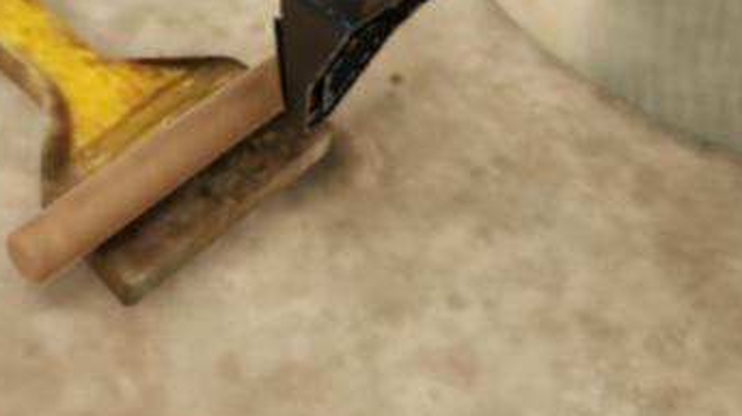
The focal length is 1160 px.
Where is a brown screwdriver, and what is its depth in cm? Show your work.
Position in the image: (39, 246)
Opposite edges: (134, 147), (168, 192)
Size in pixels = √((168 - 134)² + (192 - 147)²) = 56 px
Physical size ≈ 1.8 cm
Distance from the camera = focal length × physical size / size in pixels = 1160 × 1.8 / 56 = 37.3 cm
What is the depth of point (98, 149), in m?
0.399
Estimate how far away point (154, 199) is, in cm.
37.6
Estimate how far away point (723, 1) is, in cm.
44.2
